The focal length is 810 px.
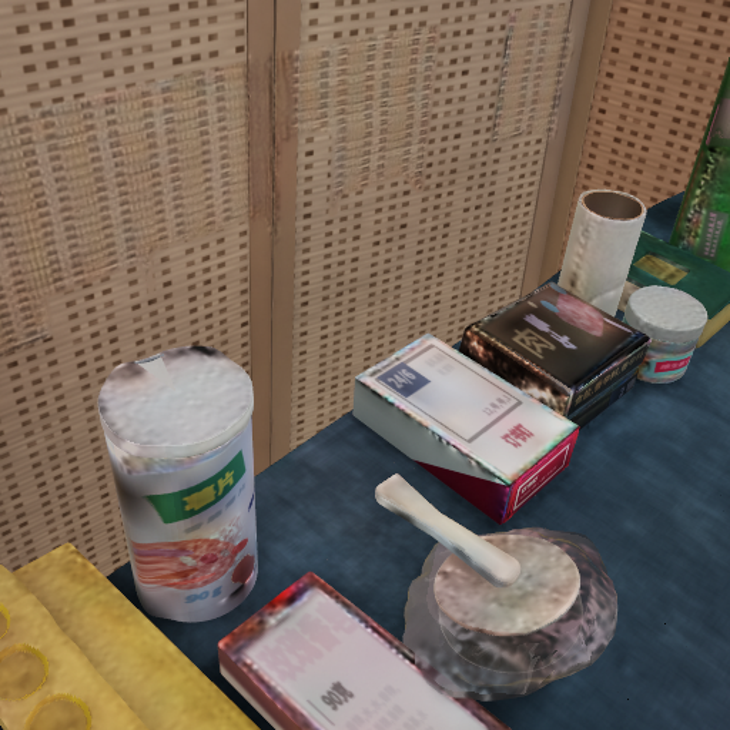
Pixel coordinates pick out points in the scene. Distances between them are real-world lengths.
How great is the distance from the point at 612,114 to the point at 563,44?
0.121 m

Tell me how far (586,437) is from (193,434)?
288 millimetres

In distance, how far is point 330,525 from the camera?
1.479 feet

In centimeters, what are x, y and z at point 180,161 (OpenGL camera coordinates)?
(-20.1, 22.2, -88.4)

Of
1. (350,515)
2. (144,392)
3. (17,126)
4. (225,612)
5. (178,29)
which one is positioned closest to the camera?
(144,392)

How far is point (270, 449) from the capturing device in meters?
1.257

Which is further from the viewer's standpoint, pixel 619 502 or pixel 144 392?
pixel 619 502

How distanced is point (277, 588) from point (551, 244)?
3.302 ft

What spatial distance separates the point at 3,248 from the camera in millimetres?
806

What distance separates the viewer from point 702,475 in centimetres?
49.8

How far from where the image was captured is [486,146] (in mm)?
1134

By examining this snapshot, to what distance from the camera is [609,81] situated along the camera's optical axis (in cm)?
112.4

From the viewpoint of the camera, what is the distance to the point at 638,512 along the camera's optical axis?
471 mm

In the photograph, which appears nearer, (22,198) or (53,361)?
(22,198)

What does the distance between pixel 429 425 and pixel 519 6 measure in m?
0.761

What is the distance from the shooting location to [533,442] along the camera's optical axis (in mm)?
464

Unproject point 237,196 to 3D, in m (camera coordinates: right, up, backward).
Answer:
(-0.151, 0.200, -0.958)
